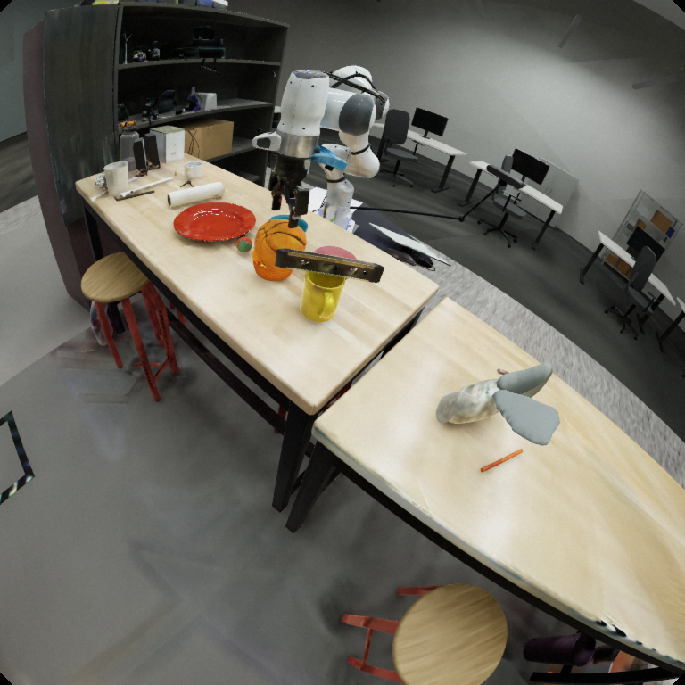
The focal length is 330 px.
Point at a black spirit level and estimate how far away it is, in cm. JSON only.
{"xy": [289, 257], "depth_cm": 65.5}
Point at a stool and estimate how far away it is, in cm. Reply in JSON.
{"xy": [109, 269], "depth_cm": 112.8}
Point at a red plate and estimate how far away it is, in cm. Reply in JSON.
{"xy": [210, 225], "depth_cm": 91.2}
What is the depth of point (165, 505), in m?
1.164
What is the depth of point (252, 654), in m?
0.822
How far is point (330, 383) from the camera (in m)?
0.630
